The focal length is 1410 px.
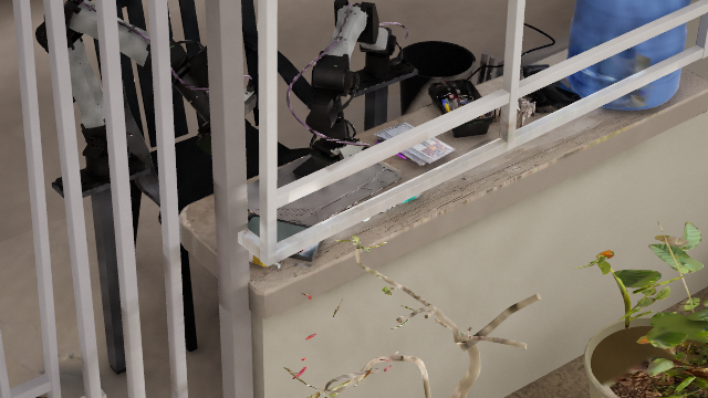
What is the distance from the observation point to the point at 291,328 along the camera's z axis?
9.929ft

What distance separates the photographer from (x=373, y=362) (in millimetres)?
2996

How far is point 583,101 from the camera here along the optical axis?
3.253 metres

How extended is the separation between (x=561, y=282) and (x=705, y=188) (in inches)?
21.31

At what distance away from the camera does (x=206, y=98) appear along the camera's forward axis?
2.974 metres

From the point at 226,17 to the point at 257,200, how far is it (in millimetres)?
691

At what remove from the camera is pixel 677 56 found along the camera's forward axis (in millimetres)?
3429

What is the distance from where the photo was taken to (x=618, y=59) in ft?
11.239

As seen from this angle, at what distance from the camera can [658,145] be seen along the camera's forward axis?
359.1cm

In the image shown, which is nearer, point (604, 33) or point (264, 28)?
point (264, 28)

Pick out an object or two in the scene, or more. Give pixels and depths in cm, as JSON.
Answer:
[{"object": "black open tool box", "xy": [437, 88], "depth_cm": 351.1}]

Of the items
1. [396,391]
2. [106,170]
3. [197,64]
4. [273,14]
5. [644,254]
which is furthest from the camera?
[644,254]

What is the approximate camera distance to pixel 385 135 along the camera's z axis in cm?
335.0

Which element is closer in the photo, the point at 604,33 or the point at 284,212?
the point at 284,212

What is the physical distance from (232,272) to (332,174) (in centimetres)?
30.0

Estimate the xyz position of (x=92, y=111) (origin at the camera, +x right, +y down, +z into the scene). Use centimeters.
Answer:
(-57.3, -19.3, 307.9)

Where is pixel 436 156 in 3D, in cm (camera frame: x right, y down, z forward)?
(19.2, -9.9, 327.2)

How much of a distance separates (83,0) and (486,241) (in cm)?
108.2
